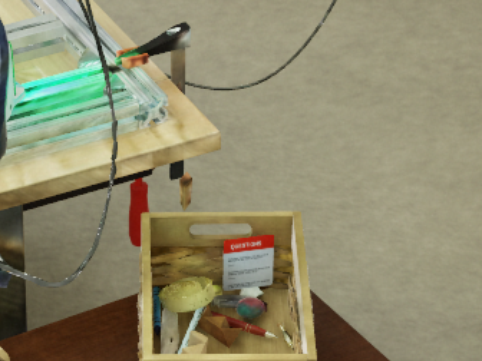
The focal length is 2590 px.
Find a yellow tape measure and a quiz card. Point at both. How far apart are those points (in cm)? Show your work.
Yellow tape measure: at (188, 291), depth: about 309.5 cm
Quiz card: at (254, 255), depth: about 312.1 cm
Difference across the image: about 9.2 cm
Depth difference = 312.1 - 309.5 = 2.6 cm
Total distance = sqrt(difference across the image^2 + depth difference^2) = sqrt(9.2^2 + 2.6^2) = 9.6 cm
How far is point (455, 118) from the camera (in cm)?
453.7
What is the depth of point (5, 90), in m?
2.846
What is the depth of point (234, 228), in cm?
428.1
